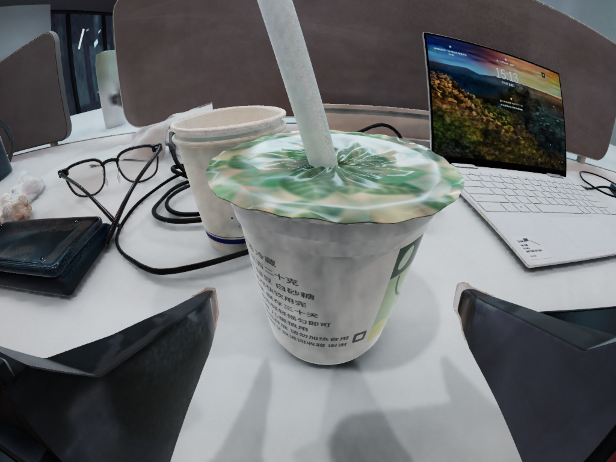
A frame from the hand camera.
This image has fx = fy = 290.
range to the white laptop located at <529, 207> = 25.8 cm
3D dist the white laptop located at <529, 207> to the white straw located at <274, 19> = 32.0 cm
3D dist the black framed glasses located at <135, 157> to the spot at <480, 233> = 38.8 cm
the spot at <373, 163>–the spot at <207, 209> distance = 12.0 cm
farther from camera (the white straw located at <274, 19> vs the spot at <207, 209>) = the spot at <207, 209>
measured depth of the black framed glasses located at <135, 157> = 30.8 cm
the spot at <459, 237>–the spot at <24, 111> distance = 111.5 cm
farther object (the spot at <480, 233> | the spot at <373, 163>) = the spot at <480, 233>
